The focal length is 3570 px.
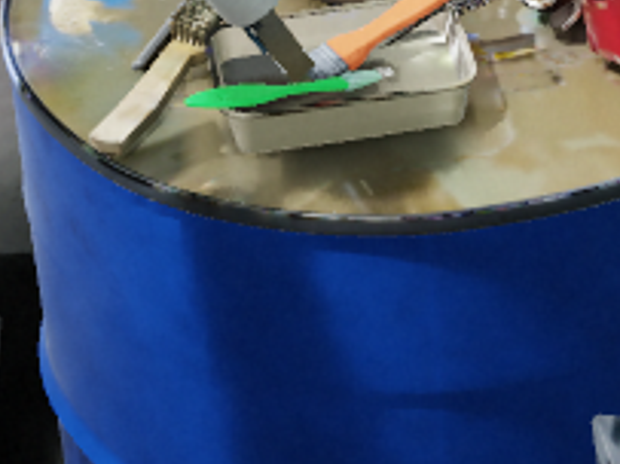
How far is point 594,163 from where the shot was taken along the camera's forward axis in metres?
2.35

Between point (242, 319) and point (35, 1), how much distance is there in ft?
1.07

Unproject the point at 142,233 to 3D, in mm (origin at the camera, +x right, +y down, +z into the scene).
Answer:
(-113, 1, 2392)

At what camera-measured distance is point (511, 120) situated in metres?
2.40

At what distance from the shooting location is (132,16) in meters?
2.54

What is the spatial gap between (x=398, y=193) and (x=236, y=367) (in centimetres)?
17.5

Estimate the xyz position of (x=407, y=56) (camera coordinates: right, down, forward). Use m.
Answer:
(0.067, -0.120, 2.443)

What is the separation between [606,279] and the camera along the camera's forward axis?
2360 mm

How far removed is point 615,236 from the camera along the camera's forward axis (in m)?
2.34

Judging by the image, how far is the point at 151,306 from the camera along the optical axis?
2428mm

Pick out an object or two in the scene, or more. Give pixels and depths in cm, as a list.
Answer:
- wooden handled wire brush (166, 68): 245.7 cm
- shallow rectangular tray (444, 80): 241.5 cm
- orange paint brush (343, 56): 242.8 cm

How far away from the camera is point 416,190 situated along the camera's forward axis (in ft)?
7.68

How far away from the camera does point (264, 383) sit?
2.41m
